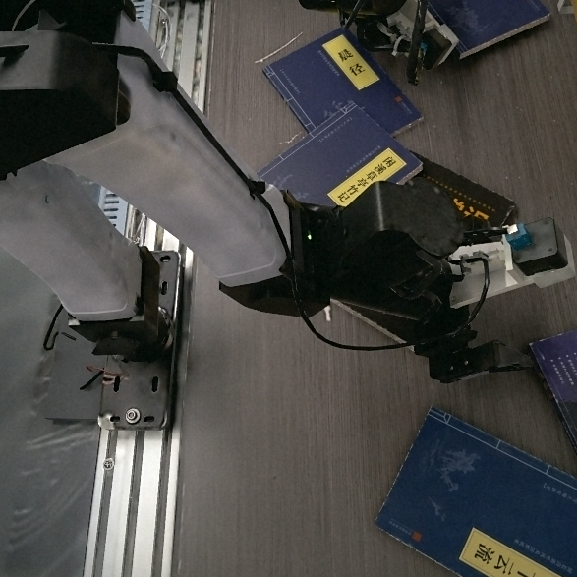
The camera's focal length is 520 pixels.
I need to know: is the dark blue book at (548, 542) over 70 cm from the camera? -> No.
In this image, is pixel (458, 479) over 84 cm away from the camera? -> No.
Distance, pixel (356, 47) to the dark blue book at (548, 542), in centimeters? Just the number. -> 61.8
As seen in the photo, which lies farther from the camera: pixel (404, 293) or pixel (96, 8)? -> pixel (404, 293)
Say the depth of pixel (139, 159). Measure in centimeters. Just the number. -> 24.2
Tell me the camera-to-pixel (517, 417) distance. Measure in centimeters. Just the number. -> 52.2
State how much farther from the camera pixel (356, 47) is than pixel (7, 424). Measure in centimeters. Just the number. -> 15.3
